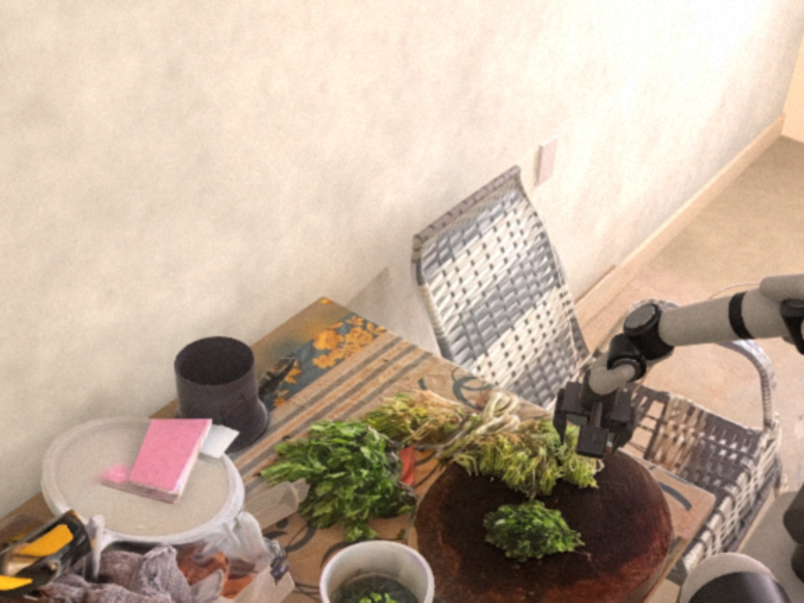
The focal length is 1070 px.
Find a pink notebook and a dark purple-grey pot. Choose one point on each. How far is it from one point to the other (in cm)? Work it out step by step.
Pink notebook: pixel (186, 441), depth ≈ 162.4 cm
Dark purple-grey pot: pixel (232, 373), depth ≈ 181.1 cm
Gap in the image plane ≈ 9.4 cm
Depth gap = 181.1 - 162.4 = 18.7 cm
Total distance = √(gap in the image plane² + depth gap²) = √(9.4² + 18.7²) = 20.9 cm
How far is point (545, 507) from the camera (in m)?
1.642
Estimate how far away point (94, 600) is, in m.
1.295
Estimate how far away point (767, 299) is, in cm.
135.8
